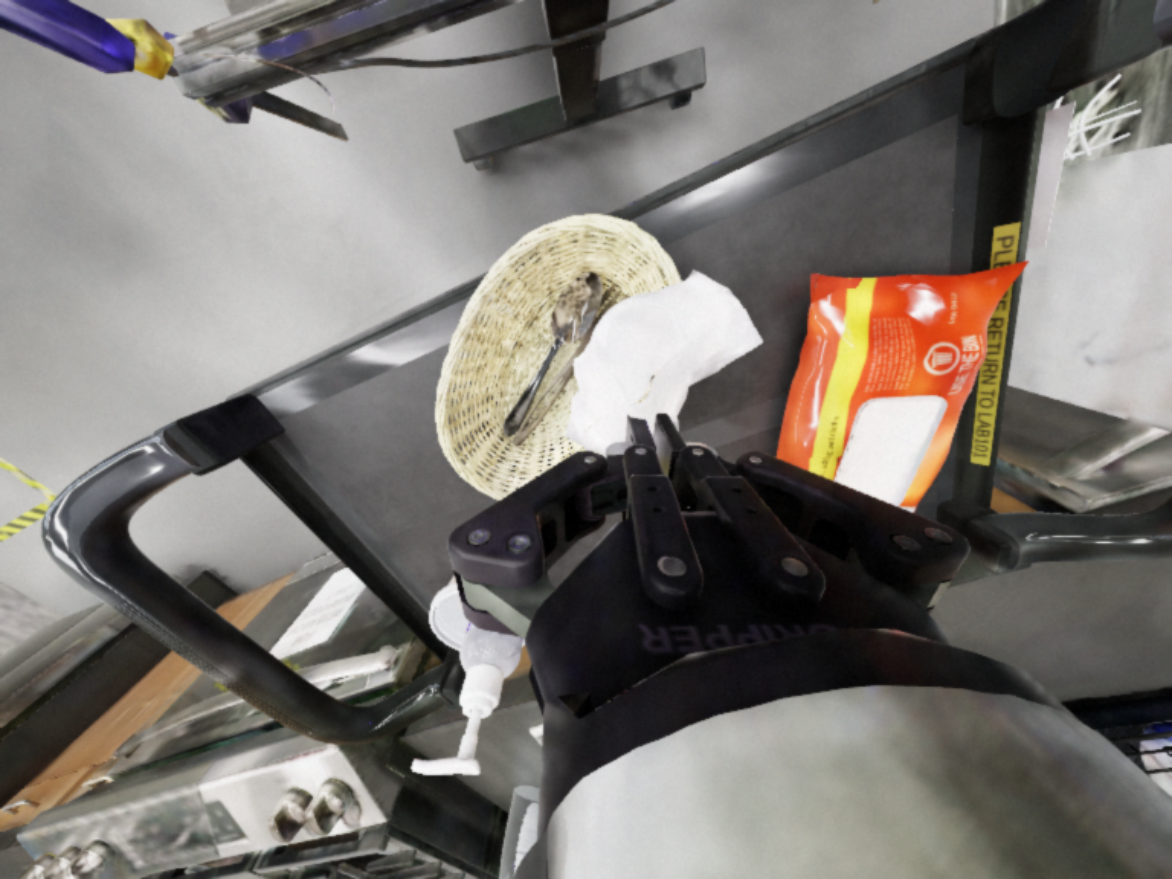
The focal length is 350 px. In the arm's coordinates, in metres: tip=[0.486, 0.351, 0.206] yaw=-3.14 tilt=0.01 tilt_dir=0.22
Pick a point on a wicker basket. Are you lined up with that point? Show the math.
Wicker basket: at (632, 263)
Going straight down, the gripper lands at: (618, 356)
Error right in the picture ≈ 0.003 m
Error up in the picture ≈ 0.073 m
Picture right, in the arm's axes = (cos(yaw), sin(yaw)) = (cos(-3.14), sin(-3.14)) = (-1.000, -0.002)
Picture up, in the arm's axes = (-sin(yaw), cos(yaw)) = (0.002, -1.000)
Move = error right × picture right + error up × picture up = 0.003 × (-1.000, -0.002) + 0.073 × (0.002, -1.000) = (-0.003, -0.073) m
New position = tip + move = (0.486, 0.351) + (-0.003, -0.073) = (0.483, 0.278) m
Distance to move = √((-0.003)² + (-0.073)²) = 0.073 m
Lined up (within 0.02 m)? 0.073 ≥ 0.02, so no
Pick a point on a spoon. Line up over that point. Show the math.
Spoon: at (571, 321)
Going straight down, the gripper lands at: (618, 356)
Error right in the picture ≈ -0.041 m
Error up in the picture ≈ 0.029 m
Picture right, in the arm's axes = (cos(yaw), sin(yaw)) = (cos(-3.14), sin(-3.14)) = (-1.000, -0.002)
Picture up, in the arm's axes = (-sin(yaw), cos(yaw)) = (0.002, -1.000)
Move = error right × picture right + error up × picture up = -0.041 × (-1.000, -0.002) + 0.029 × (0.002, -1.000) = (0.041, -0.029) m
New position = tip + move = (0.486, 0.351) + (0.041, -0.029) = (0.527, 0.322) m
Distance to move = √(0.041² + (-0.029)²) = 0.050 m
Lined up before the move (within 0.02 m)? 0.050 ≥ 0.02, so no
